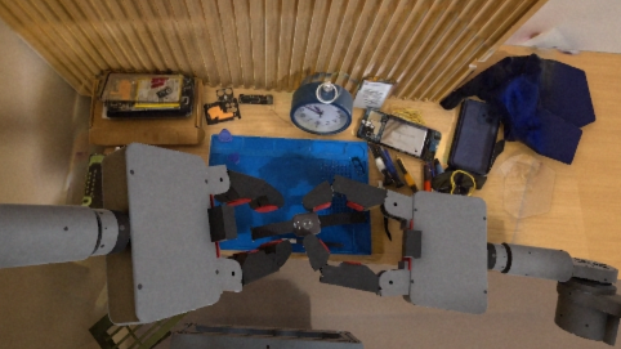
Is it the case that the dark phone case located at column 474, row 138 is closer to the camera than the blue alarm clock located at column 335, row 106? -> No
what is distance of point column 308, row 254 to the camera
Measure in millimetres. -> 569 mm
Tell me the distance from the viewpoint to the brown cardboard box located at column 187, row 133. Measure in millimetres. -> 677 mm
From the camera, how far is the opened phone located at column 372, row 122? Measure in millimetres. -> 750 mm
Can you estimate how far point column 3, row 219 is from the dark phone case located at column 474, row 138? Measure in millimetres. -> 780 mm
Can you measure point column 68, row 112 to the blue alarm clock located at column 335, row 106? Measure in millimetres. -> 586 mm
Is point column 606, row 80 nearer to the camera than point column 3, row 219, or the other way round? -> Point column 3, row 219
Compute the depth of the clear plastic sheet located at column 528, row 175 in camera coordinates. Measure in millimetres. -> 771 mm
